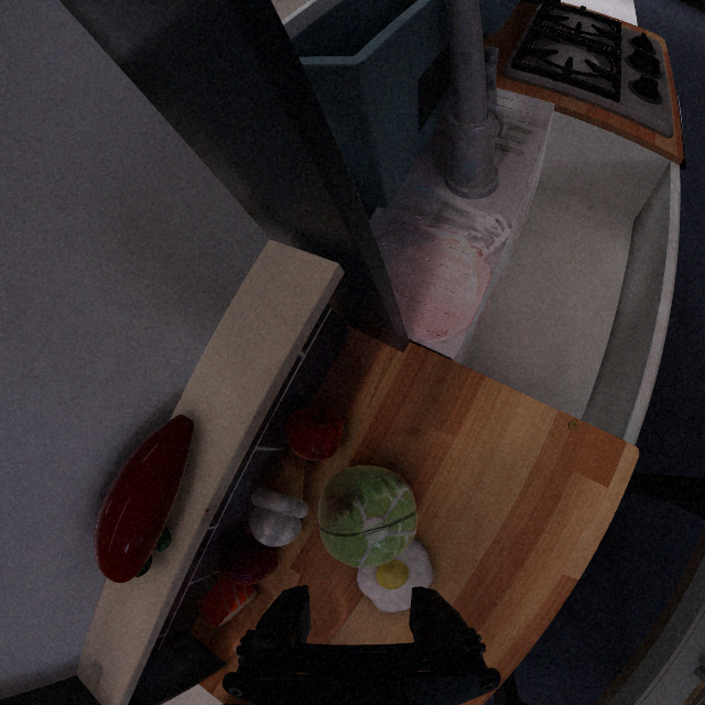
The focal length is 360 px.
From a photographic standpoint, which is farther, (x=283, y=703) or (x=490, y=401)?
(x=490, y=401)

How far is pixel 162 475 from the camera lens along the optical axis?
121 mm

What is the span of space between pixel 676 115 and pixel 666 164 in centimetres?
9.5

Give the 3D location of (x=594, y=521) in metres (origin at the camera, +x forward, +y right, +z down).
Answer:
(0.195, 0.170, 0.119)

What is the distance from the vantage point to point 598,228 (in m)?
0.379

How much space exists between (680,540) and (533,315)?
74.7cm

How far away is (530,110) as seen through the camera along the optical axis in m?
0.293

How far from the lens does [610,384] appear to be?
286 millimetres

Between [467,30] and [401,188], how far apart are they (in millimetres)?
166

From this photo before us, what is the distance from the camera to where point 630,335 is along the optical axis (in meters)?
0.277

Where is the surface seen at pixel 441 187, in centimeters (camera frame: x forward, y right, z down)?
(29.4, 7.9, -14.7)

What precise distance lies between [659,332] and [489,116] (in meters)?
0.219

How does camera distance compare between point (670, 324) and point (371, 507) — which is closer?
point (371, 507)

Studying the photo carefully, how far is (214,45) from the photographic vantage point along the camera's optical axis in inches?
2.13

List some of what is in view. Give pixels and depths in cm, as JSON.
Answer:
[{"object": "red toy vegetable", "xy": [311, 432], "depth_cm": 22.7}, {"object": "tap spout", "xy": [461, 41], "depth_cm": 15.3}, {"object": "green toy cabbage", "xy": [388, 545], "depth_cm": 18.0}]

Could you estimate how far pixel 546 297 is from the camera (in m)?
0.378

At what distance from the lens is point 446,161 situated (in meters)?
0.300

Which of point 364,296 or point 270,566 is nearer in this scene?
point 364,296
